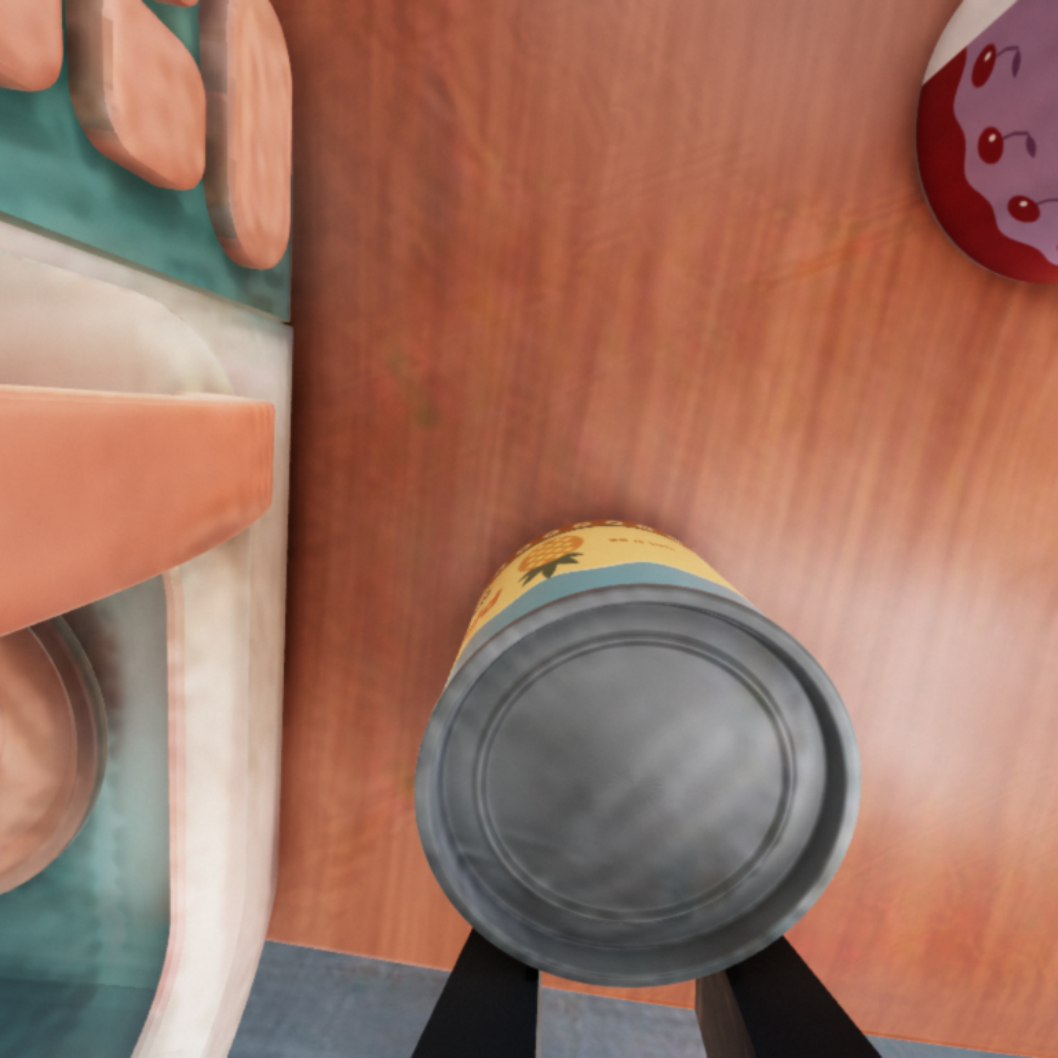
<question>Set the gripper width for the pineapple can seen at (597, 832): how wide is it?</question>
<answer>66 mm</answer>
